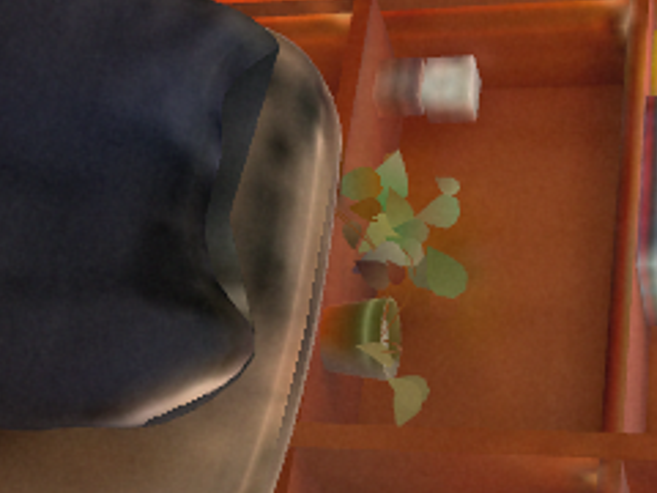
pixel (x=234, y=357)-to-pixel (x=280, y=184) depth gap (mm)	186
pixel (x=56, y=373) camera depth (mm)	836
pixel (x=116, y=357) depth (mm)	827
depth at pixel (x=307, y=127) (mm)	1041
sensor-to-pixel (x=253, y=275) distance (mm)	999
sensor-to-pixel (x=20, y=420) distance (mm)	833
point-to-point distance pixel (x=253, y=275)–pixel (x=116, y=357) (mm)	188
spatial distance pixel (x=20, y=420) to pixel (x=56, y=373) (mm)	30
